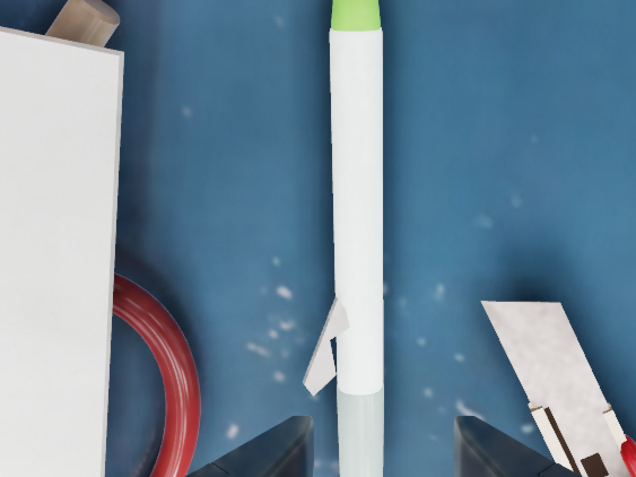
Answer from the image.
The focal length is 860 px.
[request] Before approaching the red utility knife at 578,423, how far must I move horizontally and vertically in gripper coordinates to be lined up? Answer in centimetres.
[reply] 4.8 centimetres right, 2.3 centimetres down
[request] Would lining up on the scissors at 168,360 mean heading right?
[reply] No
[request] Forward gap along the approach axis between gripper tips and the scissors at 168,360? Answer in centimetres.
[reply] 3.6 centimetres
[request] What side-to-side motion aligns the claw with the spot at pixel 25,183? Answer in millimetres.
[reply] 70 millimetres left
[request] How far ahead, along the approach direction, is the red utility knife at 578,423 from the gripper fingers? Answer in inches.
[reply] 1.5 inches
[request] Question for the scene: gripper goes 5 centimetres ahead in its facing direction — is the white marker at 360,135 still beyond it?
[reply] No
